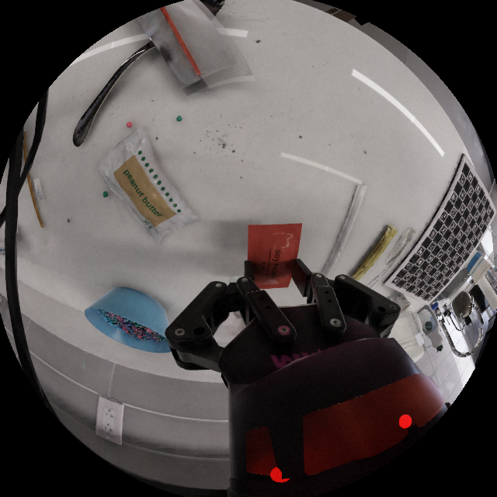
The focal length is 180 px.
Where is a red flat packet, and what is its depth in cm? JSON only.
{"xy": [274, 247], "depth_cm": 15.3}
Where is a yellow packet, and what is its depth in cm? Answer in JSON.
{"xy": [369, 259], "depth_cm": 22.0}
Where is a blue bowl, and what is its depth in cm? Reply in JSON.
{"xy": [121, 304], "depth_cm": 19.8}
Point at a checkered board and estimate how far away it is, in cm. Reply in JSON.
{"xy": [432, 273], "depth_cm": 22.2}
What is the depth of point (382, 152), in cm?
12.9
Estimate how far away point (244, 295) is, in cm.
10.6
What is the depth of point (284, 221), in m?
0.184
